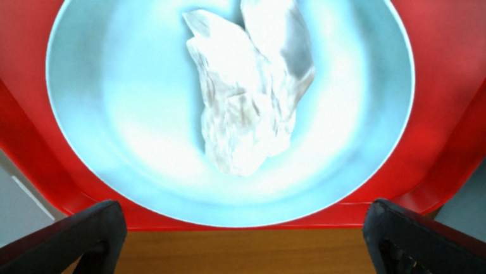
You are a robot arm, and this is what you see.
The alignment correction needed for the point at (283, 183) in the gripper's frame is 0.030 m right and 0.056 m down.
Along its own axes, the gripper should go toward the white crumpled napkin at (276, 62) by 0.015 m right and 0.041 m up.
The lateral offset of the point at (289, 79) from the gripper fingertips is 0.021 m right.
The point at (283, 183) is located 0.115 m from the end effector's fingertips.
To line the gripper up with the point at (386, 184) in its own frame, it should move 0.112 m right and 0.060 m down.
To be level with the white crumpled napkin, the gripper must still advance 0.055 m.
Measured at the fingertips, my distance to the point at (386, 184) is 0.161 m.
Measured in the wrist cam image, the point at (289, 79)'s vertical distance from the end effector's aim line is 0.033 m up.
